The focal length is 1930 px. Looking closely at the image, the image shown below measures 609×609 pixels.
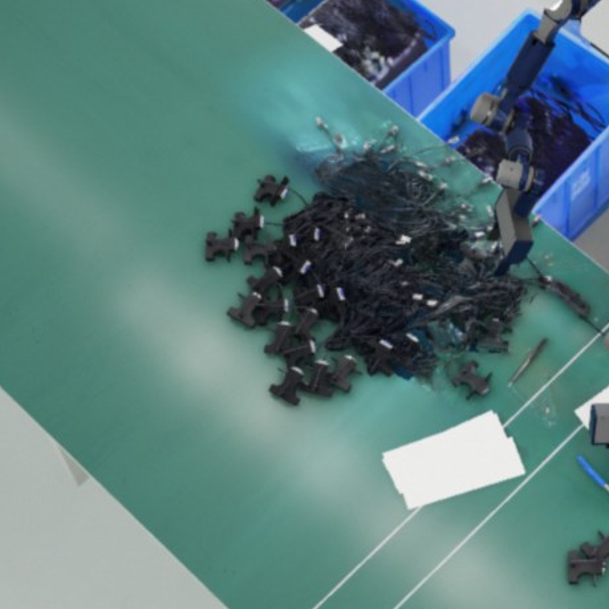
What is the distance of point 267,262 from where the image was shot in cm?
465.3

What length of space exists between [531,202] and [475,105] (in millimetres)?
323

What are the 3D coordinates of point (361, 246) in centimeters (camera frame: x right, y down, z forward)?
(13.5, -13.9, 459.2)

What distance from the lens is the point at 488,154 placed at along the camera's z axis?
5148 millimetres

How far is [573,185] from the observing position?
506.9cm

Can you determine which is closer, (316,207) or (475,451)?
(475,451)

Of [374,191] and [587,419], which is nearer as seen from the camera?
[587,419]

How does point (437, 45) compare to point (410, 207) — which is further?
point (437, 45)

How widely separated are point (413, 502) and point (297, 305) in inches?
22.34

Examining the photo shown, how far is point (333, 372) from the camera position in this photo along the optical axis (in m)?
4.49

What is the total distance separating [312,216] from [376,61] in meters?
0.82

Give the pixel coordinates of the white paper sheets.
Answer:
(462, 446)

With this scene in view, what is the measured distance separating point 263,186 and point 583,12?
91.0 cm

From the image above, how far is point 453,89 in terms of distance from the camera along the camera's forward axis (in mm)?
5121

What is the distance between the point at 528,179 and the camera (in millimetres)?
4229

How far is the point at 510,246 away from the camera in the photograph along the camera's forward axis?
4.36 metres

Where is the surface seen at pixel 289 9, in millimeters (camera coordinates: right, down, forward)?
(-41, -831, 5480)

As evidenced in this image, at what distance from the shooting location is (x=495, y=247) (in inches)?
182.10
